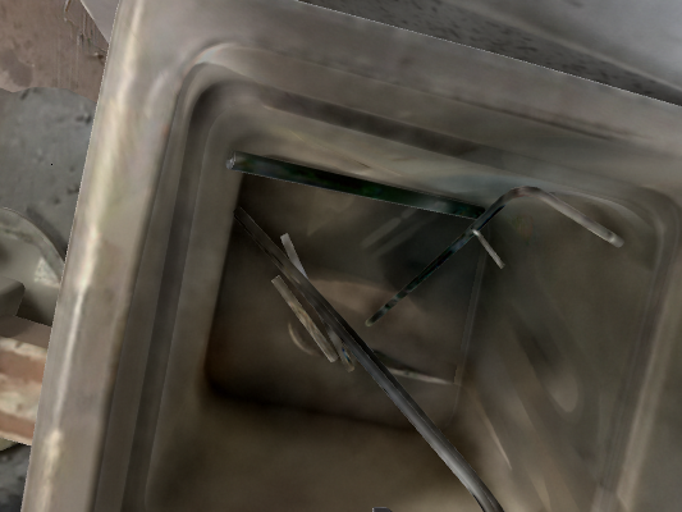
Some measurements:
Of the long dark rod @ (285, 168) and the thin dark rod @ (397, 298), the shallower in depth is the long dark rod.
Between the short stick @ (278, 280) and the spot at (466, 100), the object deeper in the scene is the short stick @ (278, 280).
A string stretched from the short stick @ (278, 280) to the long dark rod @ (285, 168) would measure 3.0 inches.
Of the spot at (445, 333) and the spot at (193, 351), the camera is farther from the spot at (445, 333).
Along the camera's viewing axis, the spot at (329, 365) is 11.8 inches out.
